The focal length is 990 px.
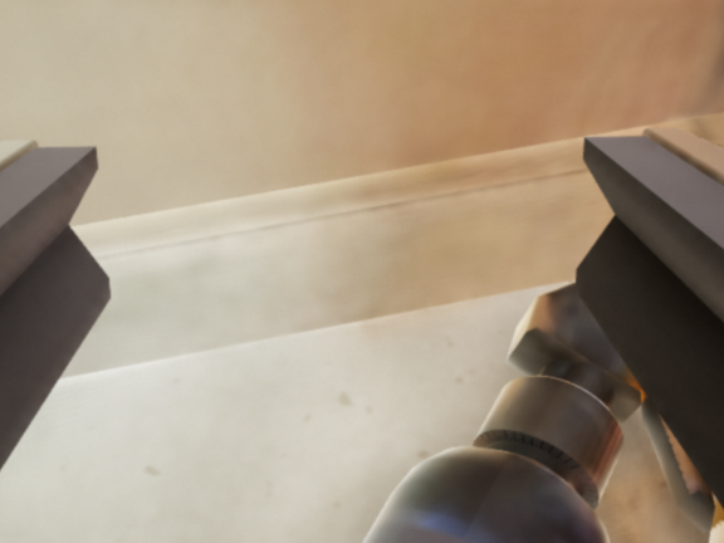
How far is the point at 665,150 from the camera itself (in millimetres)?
114

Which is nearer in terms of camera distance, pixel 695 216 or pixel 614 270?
pixel 695 216

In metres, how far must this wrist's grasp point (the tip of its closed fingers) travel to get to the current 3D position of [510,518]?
0.084

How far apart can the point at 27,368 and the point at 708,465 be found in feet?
0.209

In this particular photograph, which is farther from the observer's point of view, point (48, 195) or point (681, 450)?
point (681, 450)

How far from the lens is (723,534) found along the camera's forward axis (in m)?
0.204

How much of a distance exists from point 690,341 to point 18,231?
0.064 meters

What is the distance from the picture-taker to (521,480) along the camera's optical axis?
0.629 feet

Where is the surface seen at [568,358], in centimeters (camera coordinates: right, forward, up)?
(4.7, 22.7, -2.0)

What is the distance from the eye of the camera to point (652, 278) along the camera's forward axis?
108 millimetres

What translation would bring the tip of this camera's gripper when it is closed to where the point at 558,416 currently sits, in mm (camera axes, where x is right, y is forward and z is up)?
(45, 80, -39)

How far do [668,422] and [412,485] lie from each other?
0.112 meters

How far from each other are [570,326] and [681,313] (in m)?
0.133

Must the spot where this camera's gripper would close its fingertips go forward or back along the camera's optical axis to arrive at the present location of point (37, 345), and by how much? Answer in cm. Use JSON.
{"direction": "back", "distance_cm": 3.0}

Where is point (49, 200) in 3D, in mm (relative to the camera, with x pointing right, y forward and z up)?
(-33, 102, 7)

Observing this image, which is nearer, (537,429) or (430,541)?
(430,541)

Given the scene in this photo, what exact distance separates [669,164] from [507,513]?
9.8cm

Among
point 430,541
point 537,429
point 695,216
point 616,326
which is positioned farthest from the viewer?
point 537,429

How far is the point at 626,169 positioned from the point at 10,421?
0.220 feet

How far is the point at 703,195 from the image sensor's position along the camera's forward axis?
94mm

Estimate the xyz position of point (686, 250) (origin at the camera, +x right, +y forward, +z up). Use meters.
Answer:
(0.028, 0.087, 0.002)

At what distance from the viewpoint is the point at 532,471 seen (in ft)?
0.641

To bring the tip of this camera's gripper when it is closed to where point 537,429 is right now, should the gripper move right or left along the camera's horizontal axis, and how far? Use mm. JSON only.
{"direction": "right", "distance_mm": 40}

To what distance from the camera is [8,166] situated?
0.111 metres

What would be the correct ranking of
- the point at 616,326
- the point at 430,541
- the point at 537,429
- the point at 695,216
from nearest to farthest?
1. the point at 695,216
2. the point at 616,326
3. the point at 430,541
4. the point at 537,429

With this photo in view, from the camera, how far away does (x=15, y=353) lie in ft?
0.315

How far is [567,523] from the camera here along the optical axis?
0.189 m
